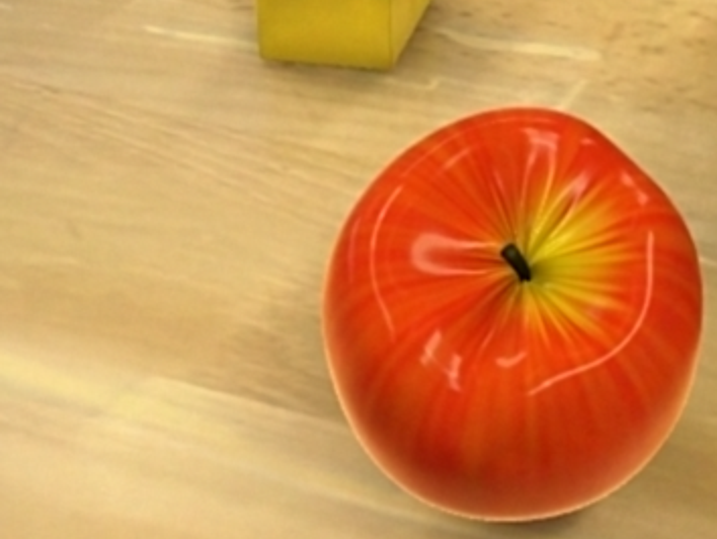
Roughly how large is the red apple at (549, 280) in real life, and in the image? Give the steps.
True span ~ 7.9 cm
Opposite edges: (372, 457), (652, 178)
Span in pixels = sqrt((652 - 372)**2 + (457 - 178)**2) = 395 px
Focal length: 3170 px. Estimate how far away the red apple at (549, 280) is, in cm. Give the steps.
Depth = focal length * true span / span in pixels = 3170 * 7.9 / 395 = 63.4 cm
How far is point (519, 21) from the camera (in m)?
0.81
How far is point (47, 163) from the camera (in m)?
0.76
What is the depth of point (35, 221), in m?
0.75
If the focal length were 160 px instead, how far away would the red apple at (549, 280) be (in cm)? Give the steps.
Depth = focal length * true span / span in pixels = 160 * 7.9 / 395 = 3.2 cm
